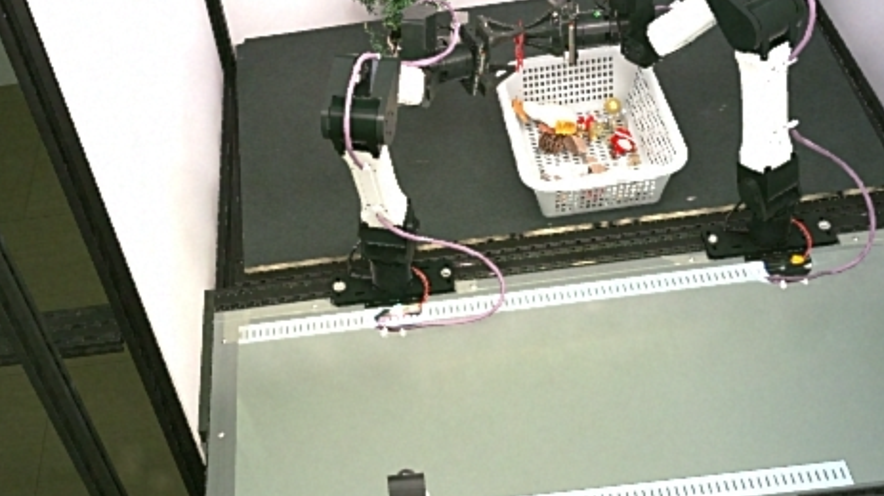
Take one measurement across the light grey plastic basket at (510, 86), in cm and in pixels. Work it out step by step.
Physical size ~ 27.6 cm
Edges: (513, 150), (669, 108)
Apparent size = sqrt((669 - 513)**2 + (150 - 108)**2) = 162 px
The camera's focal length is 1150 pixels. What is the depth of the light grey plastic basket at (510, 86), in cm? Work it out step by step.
Distance from the camera = focal length * physical size / apparent size = 1150 * 27.6 / 162 = 195.9 cm
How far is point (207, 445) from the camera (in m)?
1.710
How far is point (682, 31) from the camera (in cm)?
174.7
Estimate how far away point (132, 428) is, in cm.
274.2
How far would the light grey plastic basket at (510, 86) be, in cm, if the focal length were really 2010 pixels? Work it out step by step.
Distance from the camera = focal length * physical size / apparent size = 2010 * 27.6 / 162 = 342.4 cm
